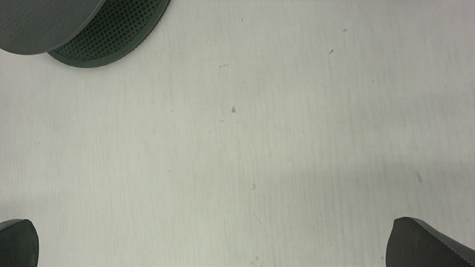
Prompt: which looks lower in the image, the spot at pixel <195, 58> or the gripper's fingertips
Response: the gripper's fingertips

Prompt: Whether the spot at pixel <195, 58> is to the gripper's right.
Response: no

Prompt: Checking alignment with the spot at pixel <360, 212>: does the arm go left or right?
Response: right

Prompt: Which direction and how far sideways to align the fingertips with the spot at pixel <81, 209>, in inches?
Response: left 5.4 in

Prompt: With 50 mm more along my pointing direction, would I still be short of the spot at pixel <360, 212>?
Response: yes

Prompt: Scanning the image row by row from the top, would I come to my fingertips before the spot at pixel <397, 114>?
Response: no

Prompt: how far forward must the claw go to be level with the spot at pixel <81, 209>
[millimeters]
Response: roughly 195 mm

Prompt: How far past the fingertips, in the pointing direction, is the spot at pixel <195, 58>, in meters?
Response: roughly 0.251 m

